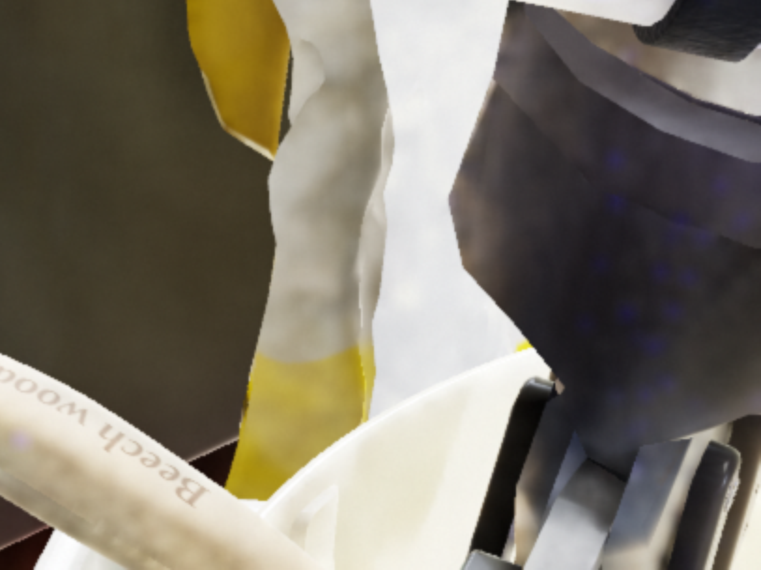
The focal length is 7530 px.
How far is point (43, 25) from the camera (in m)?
1.432
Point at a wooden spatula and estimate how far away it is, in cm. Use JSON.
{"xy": [17, 456], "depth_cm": 118.1}
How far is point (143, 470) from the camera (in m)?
1.184
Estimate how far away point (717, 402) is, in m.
1.093
